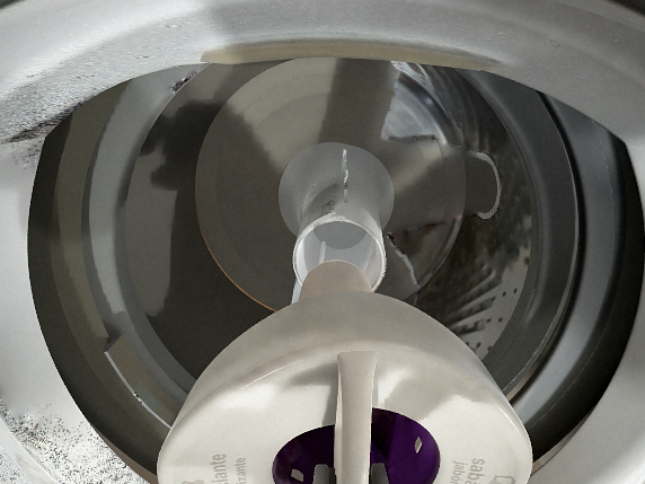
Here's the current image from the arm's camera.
[INFO] distance camera to pixel <306, 476> (centimetres): 14.5
[INFO] range pixel <589, 228> to the white plastic container located at <346, 393> (centimetres): 26.9
[INFO] lens-to-pixel <589, 228> distance (centimetres): 25.5
[INFO] depth at the white plastic container located at <346, 393> (centimetres): 8.7
[INFO] pixel <267, 126> to pixel <220, 81> straight line (centimetres): 14.1
[INFO] farther target (pixel <220, 81>, pixel <267, 126>): pixel <267, 126>
